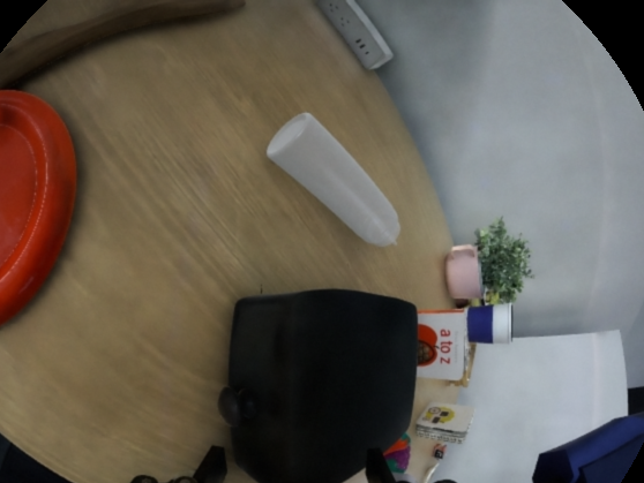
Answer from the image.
Aligning the TCP with the squeeze bottle located at (358, 191) requires a shift to the right.
The spot at (383, 359) is located 3.7 in from the end effector's fingertips.
From the wrist cam's viewpoint, getting the tool on the spot at (462, 354) means going up.
Right now, the spot at (193, 337) is 4.0 in from the gripper tips.
To reach the spot at (462, 354), the hand has to go right.
The forward distance from the fingertips along the gripper's pointing direction to the squeeze bottle located at (358, 191) is 2.4 in.
